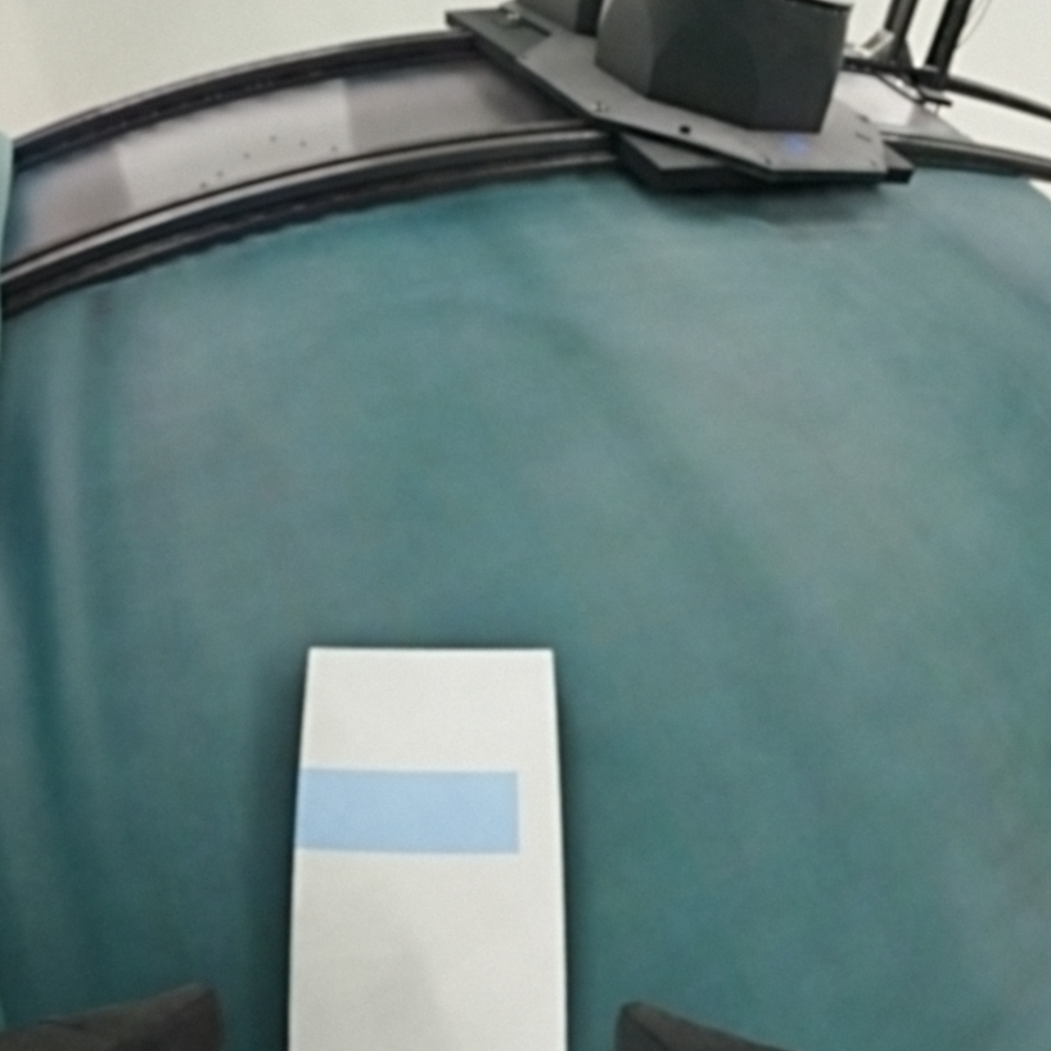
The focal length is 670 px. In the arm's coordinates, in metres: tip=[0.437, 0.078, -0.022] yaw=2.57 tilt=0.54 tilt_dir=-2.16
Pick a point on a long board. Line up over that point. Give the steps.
Long board: at (451, 873)
Spot straight below the gripper: (429, 992)
Gap right in the image ≈ 0.004 m
Gap up in the image ≈ 0.024 m
Image right, in the arm's axes = (cos(yaw), sin(yaw)) = (cos(2.57), sin(2.57)) = (-0.841, 0.541)
Image up, in the arm's axes = (-sin(yaw), cos(yaw)) = (-0.541, -0.841)
Move = gap right × image right + gap up × image up = 0.004 × (-0.841, 0.541) + 0.024 × (-0.541, -0.841) = (-0.016, -0.018) m
Goal = tip + move = (0.437, 0.078) + (-0.016, -0.018) = (0.421, 0.060) m
Distance to move = √((-0.016)² + (-0.018)²) = 0.024 m
Lined up before the move (within 0.02 m)? 0.024 ≥ 0.02, so no
